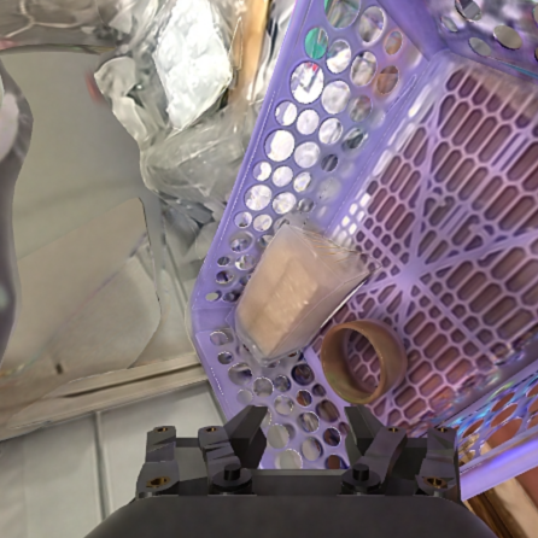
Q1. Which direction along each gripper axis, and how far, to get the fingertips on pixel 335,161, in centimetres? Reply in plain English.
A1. In the end effector's frame, the offset from the fingertips to pixel 335,161 is 3 cm to the right, 25 cm up and 14 cm forward.

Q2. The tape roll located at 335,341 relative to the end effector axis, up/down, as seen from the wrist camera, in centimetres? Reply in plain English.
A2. Shift 4 cm up to line up.

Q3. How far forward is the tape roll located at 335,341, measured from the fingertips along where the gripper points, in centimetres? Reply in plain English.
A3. Around 17 cm forward.

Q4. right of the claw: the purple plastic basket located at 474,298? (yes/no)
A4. Yes

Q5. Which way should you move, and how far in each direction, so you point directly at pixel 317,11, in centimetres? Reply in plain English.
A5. Just 1 cm to the right and 30 cm up.

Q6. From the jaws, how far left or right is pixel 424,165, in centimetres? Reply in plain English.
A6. Approximately 12 cm to the right.

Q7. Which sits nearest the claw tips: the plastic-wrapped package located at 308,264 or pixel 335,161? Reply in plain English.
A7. It would be the plastic-wrapped package located at 308,264.

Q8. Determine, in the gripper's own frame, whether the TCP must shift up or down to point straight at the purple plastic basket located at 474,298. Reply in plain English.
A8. In the tool frame, pointing straight at the purple plastic basket located at 474,298 requires the gripper to move up.

